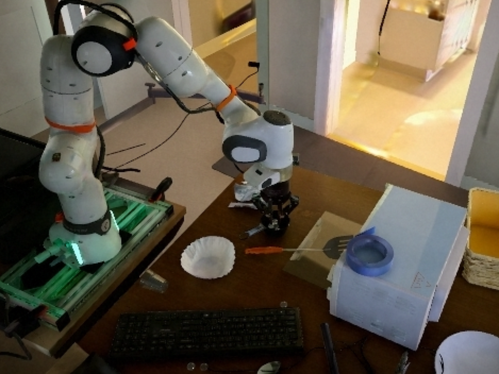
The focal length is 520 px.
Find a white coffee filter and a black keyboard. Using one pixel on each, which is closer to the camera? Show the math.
White coffee filter: at (215, 257), depth ≈ 146.0 cm
Black keyboard: at (270, 340), depth ≈ 122.9 cm
Compare the depths: 122.9 < 146.0
Closer to the camera: black keyboard
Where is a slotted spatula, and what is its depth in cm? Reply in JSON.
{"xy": [333, 250], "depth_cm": 143.6}
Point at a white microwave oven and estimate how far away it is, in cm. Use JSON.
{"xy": [400, 320], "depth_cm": 116.4}
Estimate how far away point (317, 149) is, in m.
3.23
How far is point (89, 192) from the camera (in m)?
1.31
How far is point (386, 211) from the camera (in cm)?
132.8
